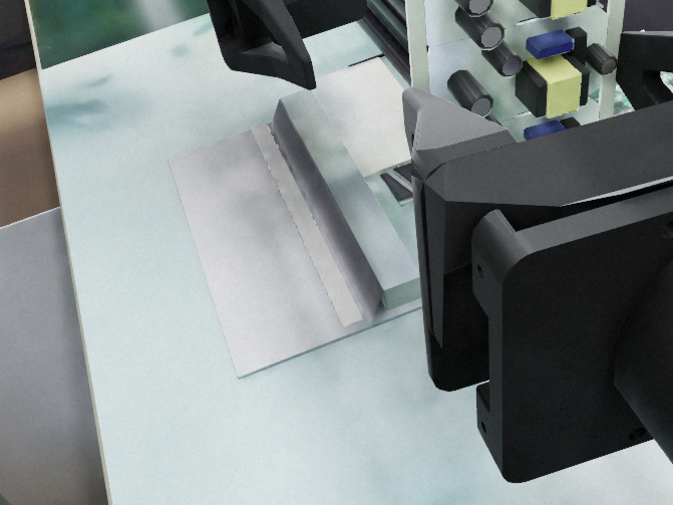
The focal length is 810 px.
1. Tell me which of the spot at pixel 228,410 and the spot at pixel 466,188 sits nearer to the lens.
The spot at pixel 466,188.
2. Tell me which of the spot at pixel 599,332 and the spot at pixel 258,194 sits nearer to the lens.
The spot at pixel 599,332.
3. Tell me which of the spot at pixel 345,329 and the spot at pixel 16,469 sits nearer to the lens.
The spot at pixel 345,329.
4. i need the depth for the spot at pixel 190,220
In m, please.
About 0.498 m.
